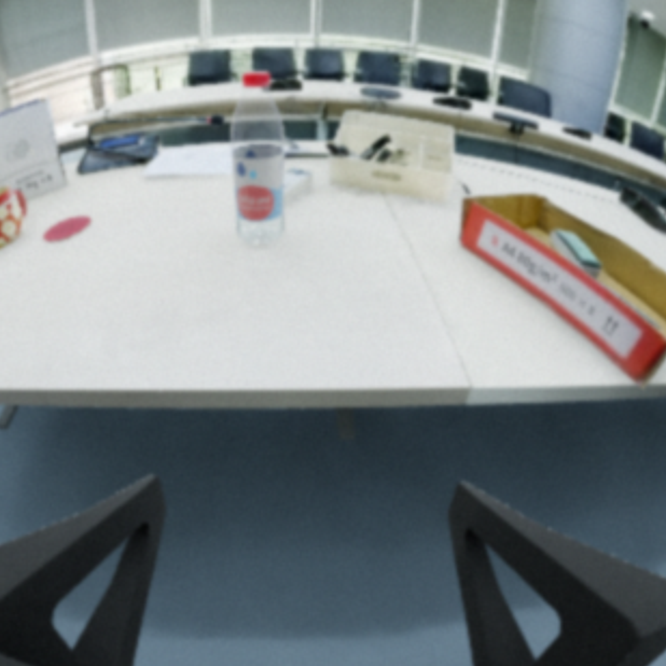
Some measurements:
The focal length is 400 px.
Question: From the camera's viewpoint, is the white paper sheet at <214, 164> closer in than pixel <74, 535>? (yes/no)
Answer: no

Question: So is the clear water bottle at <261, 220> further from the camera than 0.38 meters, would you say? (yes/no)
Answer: yes

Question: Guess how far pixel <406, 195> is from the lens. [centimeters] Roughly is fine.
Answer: approx. 70 centimeters

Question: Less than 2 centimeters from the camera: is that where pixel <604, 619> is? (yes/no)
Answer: no

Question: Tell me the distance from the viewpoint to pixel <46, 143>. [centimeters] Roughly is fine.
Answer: approx. 65 centimeters

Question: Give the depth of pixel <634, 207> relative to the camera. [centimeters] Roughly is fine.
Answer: approx. 93 centimeters

